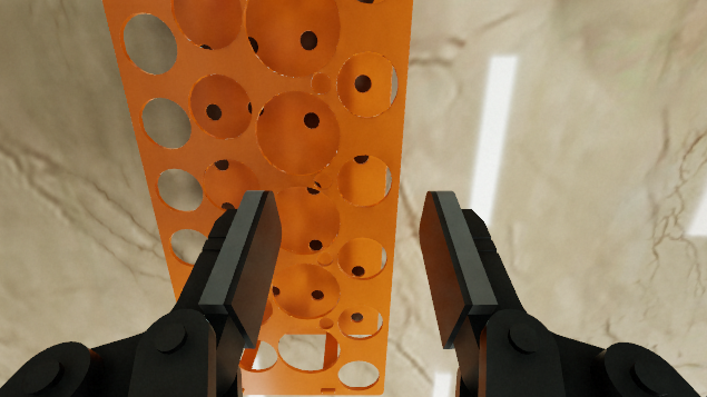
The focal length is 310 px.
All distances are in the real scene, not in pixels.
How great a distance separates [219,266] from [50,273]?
0.210 m

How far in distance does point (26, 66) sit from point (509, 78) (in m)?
0.241

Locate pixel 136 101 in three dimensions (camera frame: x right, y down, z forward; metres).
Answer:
(-0.076, -0.034, 0.108)

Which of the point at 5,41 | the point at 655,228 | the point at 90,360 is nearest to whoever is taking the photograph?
the point at 90,360

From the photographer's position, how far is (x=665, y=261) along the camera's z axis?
0.644 ft

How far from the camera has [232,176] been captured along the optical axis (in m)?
0.161

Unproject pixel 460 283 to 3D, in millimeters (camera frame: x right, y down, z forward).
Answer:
(22, 18, 64)

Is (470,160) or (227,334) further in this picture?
(470,160)

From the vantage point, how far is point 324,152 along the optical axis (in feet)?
0.515

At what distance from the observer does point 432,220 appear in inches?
3.31

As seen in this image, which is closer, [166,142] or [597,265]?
[166,142]

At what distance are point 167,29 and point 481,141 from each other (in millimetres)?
167

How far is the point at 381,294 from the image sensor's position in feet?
0.456

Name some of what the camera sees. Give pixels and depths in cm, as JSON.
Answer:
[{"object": "orange test tube rack", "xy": [365, 123], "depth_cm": 11.1}]

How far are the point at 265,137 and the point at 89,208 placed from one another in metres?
0.119

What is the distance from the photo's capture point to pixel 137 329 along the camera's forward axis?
0.699ft

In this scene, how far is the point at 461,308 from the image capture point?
2.46 inches

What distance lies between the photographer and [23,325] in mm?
211
